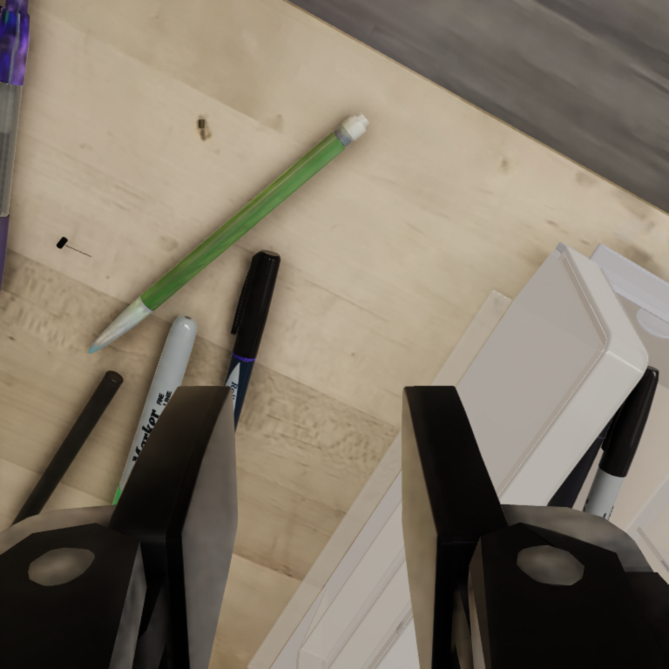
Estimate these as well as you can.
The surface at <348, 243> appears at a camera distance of 12.6 in.
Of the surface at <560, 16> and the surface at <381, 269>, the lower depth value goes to the surface at <381, 269>.
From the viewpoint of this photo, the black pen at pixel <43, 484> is 13.5 in away.
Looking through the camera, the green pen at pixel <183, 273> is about 12.3 in away.
